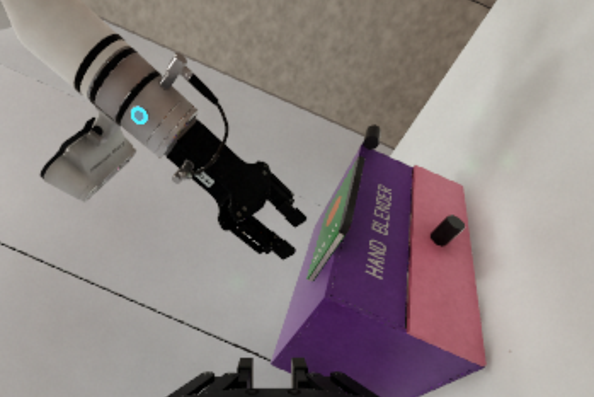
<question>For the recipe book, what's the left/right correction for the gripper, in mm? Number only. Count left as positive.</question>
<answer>-58</answer>
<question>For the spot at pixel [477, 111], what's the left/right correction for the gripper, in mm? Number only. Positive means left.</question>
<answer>-261</answer>
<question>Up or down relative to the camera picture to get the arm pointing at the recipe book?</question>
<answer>up</answer>
